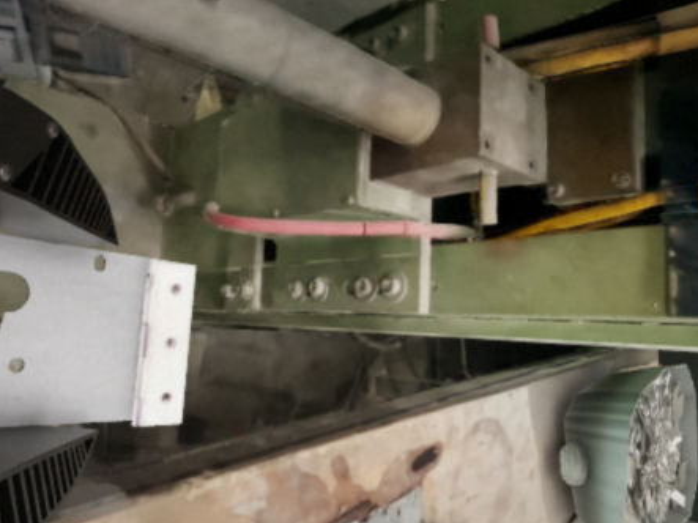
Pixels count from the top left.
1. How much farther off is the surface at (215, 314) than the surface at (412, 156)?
0.406 m
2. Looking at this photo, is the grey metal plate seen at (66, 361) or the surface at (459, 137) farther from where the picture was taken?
The surface at (459, 137)
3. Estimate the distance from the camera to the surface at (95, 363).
0.175 m
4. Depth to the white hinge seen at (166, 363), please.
0.189 m
